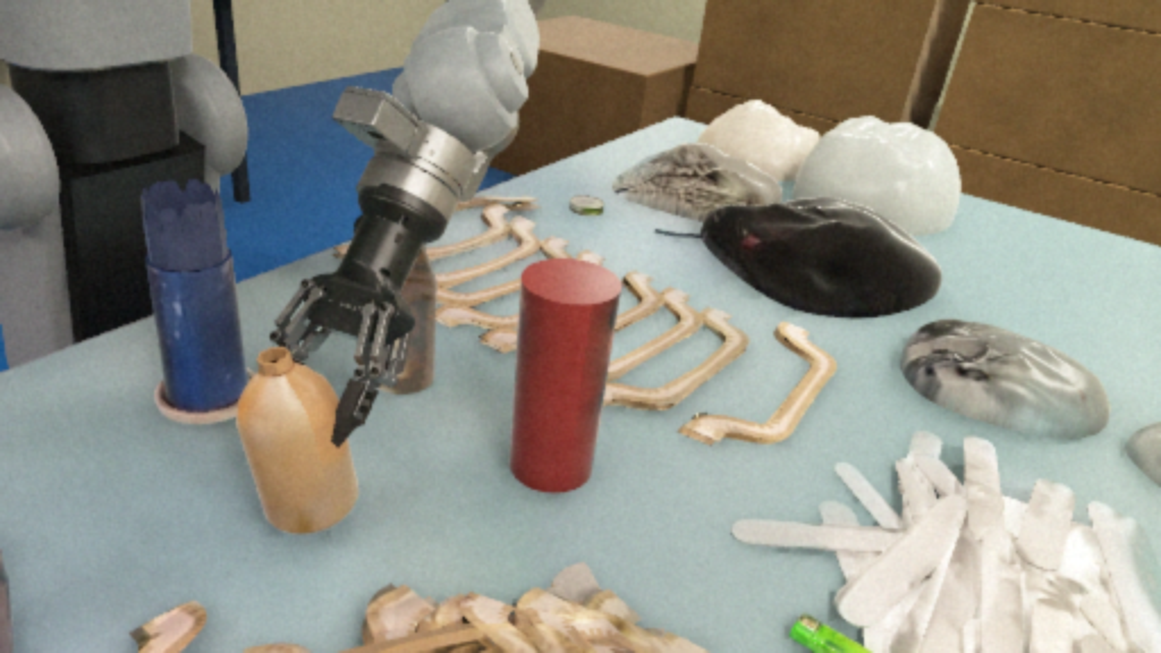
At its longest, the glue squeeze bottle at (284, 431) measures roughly 14.1 cm.
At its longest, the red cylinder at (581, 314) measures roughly 19.5 cm.
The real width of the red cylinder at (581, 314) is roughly 7.3 cm.
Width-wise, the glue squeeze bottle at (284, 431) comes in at 6.2 cm.
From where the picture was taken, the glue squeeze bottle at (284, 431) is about 55.2 cm away.
